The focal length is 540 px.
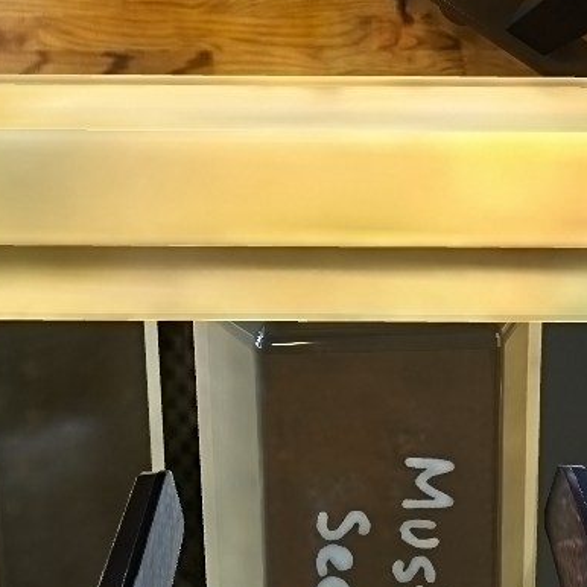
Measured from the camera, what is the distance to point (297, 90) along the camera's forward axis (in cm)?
6.1

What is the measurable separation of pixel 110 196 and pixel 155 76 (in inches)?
0.86

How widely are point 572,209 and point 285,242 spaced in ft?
0.089

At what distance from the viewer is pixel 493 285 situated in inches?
3.17

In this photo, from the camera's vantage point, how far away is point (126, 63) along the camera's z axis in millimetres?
892

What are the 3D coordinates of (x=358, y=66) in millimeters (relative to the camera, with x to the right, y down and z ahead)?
(108, -381, 858)

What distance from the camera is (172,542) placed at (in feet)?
0.388

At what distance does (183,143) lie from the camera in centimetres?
5.0

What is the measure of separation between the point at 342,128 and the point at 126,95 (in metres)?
0.027

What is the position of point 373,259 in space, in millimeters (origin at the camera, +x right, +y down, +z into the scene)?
(12, -5, 81)

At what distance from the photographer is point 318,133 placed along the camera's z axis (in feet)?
0.159

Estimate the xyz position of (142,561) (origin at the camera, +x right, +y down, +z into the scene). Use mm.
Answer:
(-25, 44, 101)

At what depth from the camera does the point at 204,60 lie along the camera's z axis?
87.9 centimetres

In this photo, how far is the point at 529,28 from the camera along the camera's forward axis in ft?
2.186

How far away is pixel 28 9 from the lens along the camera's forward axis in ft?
2.909

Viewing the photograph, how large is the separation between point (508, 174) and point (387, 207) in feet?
0.038

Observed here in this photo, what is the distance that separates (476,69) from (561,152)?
918mm

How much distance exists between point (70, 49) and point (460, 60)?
651mm
